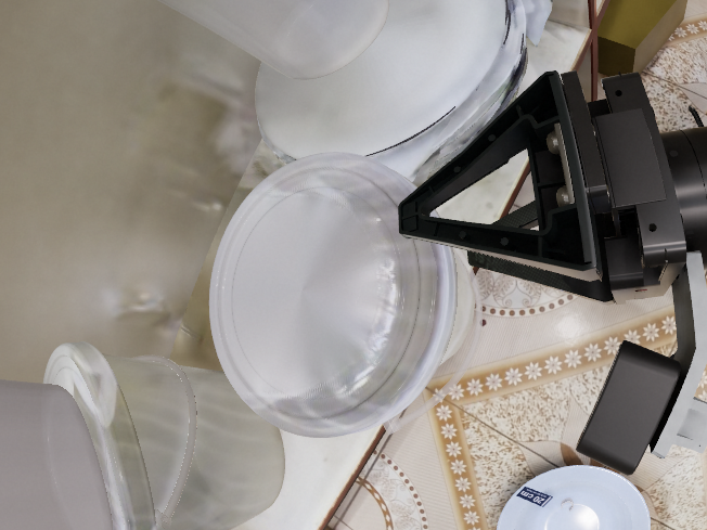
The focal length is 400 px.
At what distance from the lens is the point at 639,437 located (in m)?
0.092

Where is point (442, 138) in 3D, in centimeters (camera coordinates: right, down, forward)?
(5.8, -8.6, 25.2)

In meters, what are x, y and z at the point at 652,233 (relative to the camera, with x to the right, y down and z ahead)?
(0.080, -0.010, 0.086)

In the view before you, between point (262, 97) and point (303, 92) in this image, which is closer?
point (303, 92)

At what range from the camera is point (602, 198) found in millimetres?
95

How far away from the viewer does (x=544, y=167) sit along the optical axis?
122 mm

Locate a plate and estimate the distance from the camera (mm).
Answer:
(611, 525), 344 mm

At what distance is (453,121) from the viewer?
0.250 meters

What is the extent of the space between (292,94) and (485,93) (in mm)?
160

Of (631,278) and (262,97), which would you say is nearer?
(631,278)

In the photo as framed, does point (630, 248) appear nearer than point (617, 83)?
No

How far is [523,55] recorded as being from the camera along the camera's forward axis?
0.260 meters

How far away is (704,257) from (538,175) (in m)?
0.069

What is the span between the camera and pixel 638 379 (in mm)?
96

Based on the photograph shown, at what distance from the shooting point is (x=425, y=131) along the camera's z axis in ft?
0.818

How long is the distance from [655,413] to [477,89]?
0.228 metres

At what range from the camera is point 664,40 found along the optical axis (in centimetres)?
39.0

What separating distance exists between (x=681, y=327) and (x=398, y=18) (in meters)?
0.285
